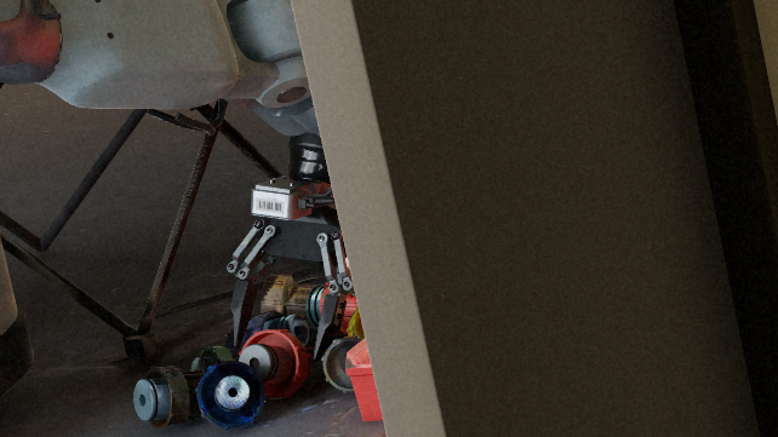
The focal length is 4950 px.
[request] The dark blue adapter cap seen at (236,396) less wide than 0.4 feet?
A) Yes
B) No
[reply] A
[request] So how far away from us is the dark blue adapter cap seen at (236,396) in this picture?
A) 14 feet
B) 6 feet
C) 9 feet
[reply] A
